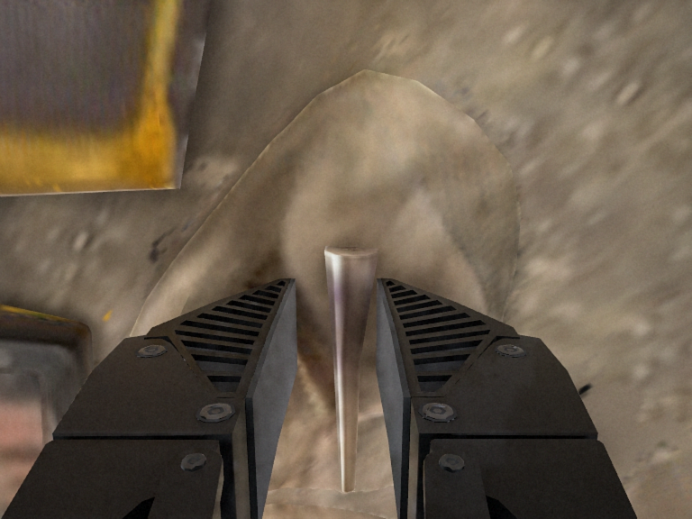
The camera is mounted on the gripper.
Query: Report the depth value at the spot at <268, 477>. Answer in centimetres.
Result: Somewhere near 9.3 cm.
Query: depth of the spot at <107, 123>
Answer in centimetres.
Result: Somewhere near 10.7 cm.
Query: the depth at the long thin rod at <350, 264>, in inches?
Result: 5.1 in from the camera.
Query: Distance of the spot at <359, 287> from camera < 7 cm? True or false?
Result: False
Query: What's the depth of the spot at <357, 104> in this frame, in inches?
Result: I'd say 4.9 in.
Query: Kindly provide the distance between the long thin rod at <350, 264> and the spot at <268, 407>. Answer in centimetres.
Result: That's roughly 4.6 cm.
